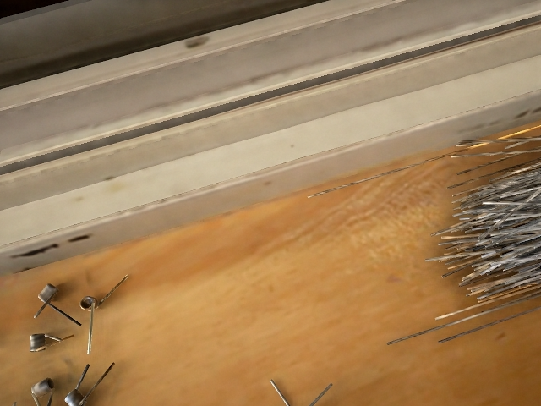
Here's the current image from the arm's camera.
1. closest to cam between pixel 13,366 and pixel 186,41?
Pixel 186,41
2. Depth of the spring @ 73,397 from the viewer?
12.9 cm
3. Depth to pixel 179,162, please.
15.5 cm
4. Does pixel 258,30 appear closer to the camera than pixel 341,372 in this picture? True or false?
True
5. In this image, is pixel 137,85 over 5 cm away from the camera? True or false?
True
